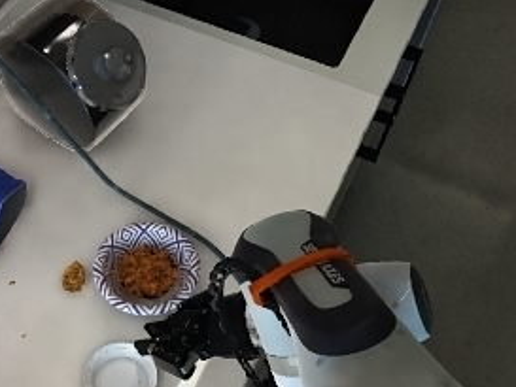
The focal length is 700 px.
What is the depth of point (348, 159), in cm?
111.2
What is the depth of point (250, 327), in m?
0.74
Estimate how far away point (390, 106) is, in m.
2.32
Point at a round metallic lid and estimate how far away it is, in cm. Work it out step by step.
Pixel: (110, 70)
Edges: (105, 19), (105, 110)
Apparent size = 110 − 19 = 91 px
Actual size ≈ 12.7 cm
Distance = focal length × actual size / apparent size = 700 × 12.7 / 91 = 97.7 cm
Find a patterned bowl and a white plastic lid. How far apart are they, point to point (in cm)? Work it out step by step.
Patterned bowl: pixel (157, 276), depth ≈ 98.4 cm
White plastic lid: pixel (121, 365), depth ≈ 92.5 cm
Difference in the image plane ≈ 12.3 cm
Depth difference = 98.4 − 92.5 = 5.9 cm
Distance = √(difference in the image plane² + depth difference²) = √(12.3² + 5.9²) = 13.6 cm
